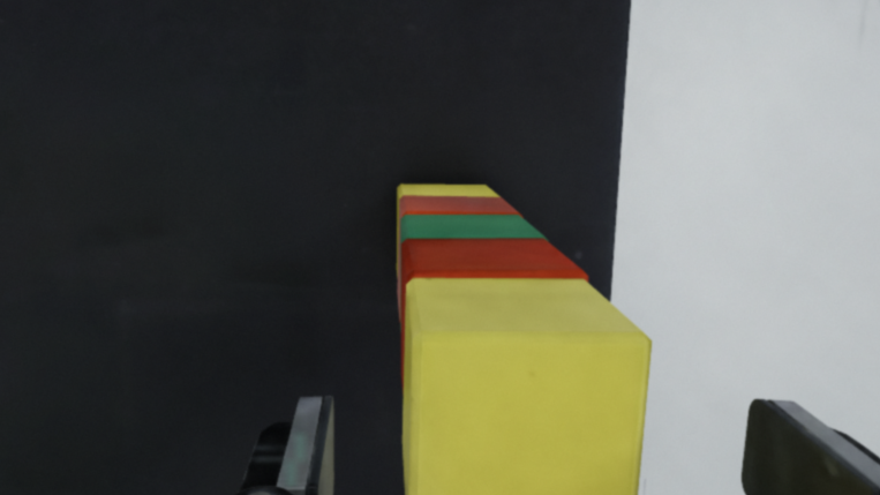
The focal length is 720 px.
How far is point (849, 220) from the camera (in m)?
0.394
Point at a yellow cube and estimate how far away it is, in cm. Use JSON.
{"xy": [553, 448], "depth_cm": 15.2}
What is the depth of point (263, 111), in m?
0.388
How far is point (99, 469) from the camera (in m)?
0.431
